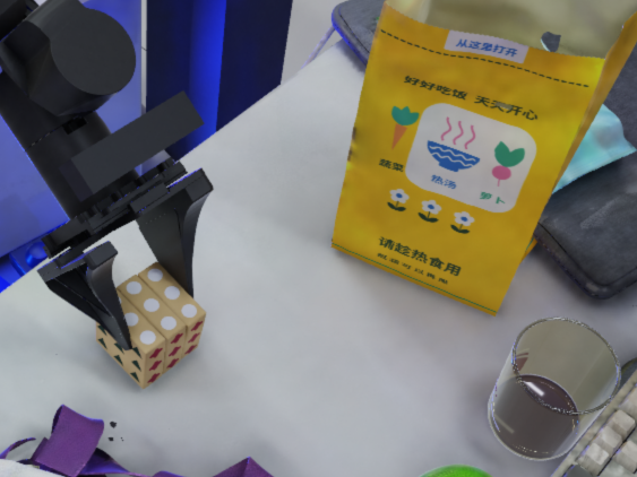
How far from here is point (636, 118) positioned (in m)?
1.06

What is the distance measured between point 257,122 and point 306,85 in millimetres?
67

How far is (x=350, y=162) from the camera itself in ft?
2.84

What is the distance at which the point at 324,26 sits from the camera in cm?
216.4

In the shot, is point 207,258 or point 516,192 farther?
point 207,258

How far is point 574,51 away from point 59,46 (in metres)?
0.38

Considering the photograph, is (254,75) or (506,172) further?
(254,75)

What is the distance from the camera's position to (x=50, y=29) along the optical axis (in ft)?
2.28

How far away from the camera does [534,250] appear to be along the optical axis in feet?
3.24

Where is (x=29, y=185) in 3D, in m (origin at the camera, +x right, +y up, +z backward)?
(-0.386, 0.070, -1.525)

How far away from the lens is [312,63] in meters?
1.08

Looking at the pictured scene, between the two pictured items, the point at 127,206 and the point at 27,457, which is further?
the point at 27,457

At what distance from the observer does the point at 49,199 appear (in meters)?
1.58

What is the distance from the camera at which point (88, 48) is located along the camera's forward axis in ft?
2.32

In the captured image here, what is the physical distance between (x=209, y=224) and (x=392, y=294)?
164 mm

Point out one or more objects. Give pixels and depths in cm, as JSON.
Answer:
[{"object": "yellow paper bag", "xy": [495, 129], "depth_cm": 80.2}, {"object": "drinking glass", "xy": [535, 382], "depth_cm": 90.0}, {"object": "patterned cube", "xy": [177, 322], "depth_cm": 83.0}]

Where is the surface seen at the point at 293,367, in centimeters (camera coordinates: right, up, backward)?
(-1.9, -10.1, -89.1)

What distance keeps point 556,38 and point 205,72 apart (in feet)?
1.94
